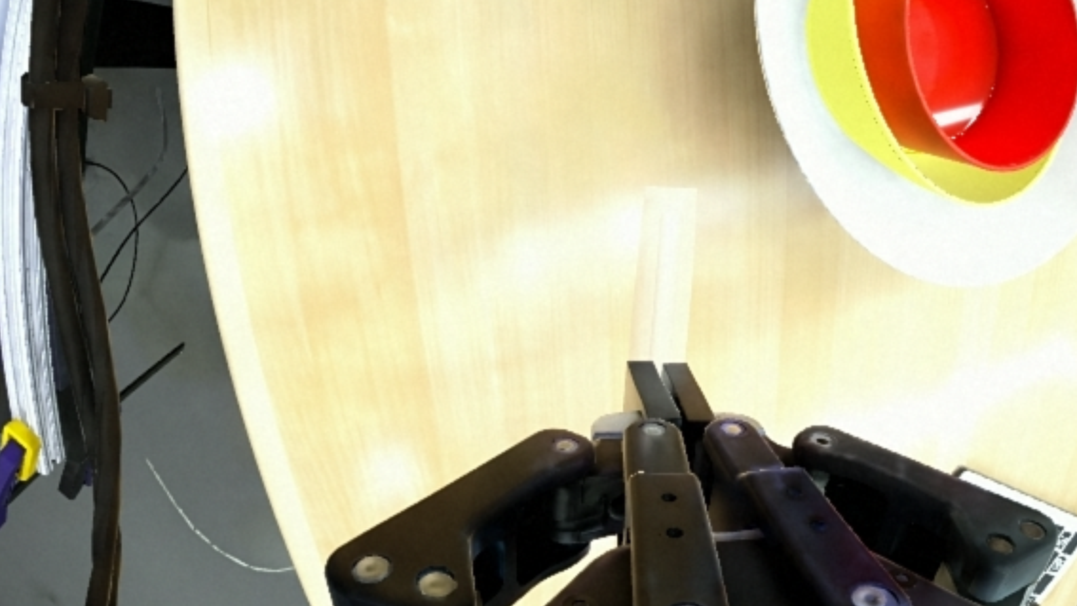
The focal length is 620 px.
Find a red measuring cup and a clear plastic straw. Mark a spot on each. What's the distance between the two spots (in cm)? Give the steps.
Red measuring cup: pixel (998, 61), depth ≈ 20.4 cm
Clear plastic straw: pixel (673, 272), depth ≈ 15.9 cm
Gap in the image plane ≈ 17.4 cm
Depth gap = 20.4 - 15.9 = 4.5 cm
Total distance = √(gap in the image plane² + depth gap²) = √(17.4² + 4.5²) = 18.0 cm
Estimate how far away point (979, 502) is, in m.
0.10
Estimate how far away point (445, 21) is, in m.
0.22
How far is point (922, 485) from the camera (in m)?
0.10
